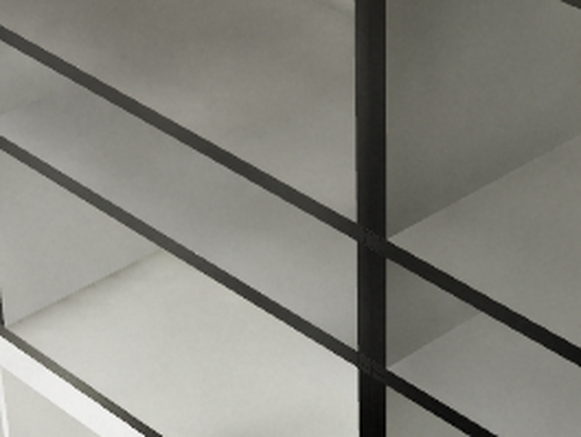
**Question:** So how far away from us is pixel (174, 27) in this picture?
a: 14.14 m
b: 7.55 m
c: 2.15 m
d: 4.03 m
**Answer:** c

**Question:** Pixel (281, 207) — depth?
a: 1.08 m
b: 2.12 m
**Answer:** b

**Question:** closest to cam between pixel (242, 326) and pixel (413, 376)?
a: pixel (242, 326)
b: pixel (413, 376)
**Answer:** b

**Question:** Now determine: pixel (358, 356) or pixel (235, 299), which is farther from the camera?
a: pixel (235, 299)
b: pixel (358, 356)
**Answer:** a

**Question:** How far does pixel (189, 354) lie from the point of view of this shot?
a: 2.36 m
b: 1.64 m
**Answer:** a

**Question:** Work out how far pixel (189, 354) is from pixel (174, 27).
a: 0.39 m
b: 0.20 m
c: 0.75 m
**Answer:** a

**Question:** What's the distance between pixel (242, 326) and pixel (358, 356)?
a: 0.49 m
b: 0.33 m
**Answer:** a

